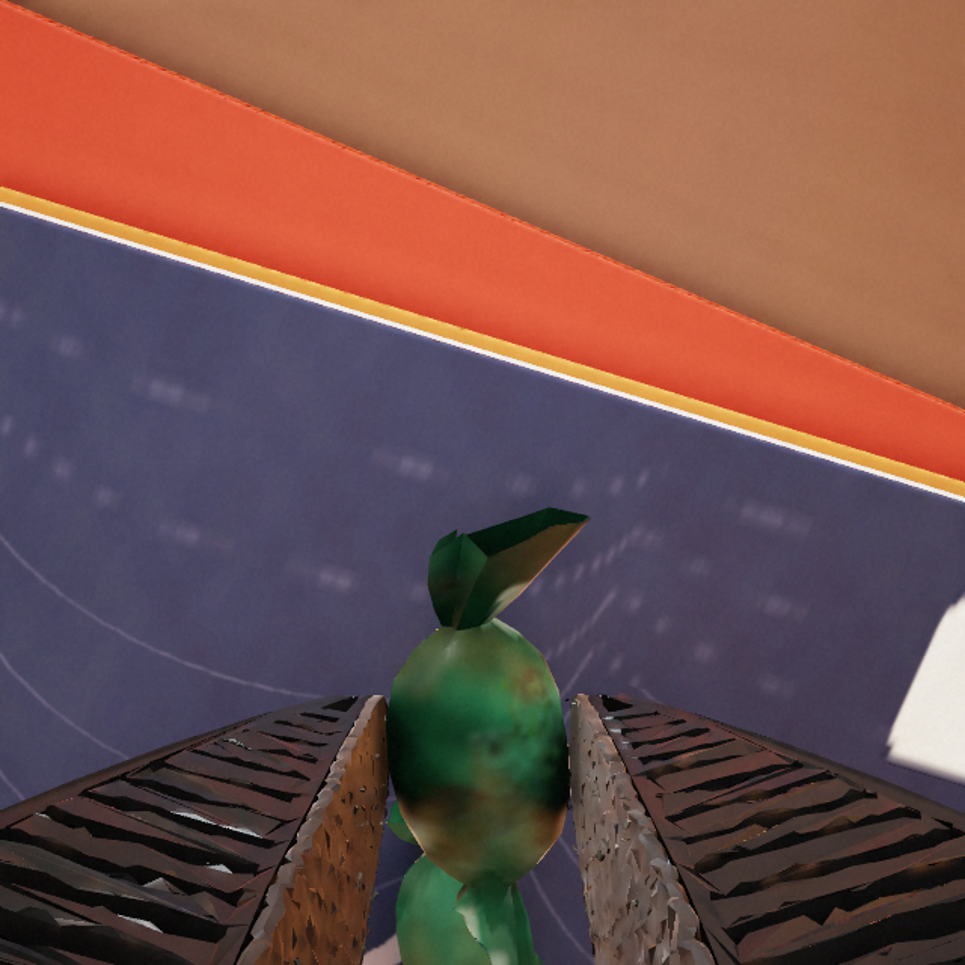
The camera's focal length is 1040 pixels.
Input: How far off is the red ledger at column 59, row 101 from the hand's fingertips? A rough figure will do.
Output: The separation between the fingertips and the red ledger at column 59, row 101 measures 5 in.
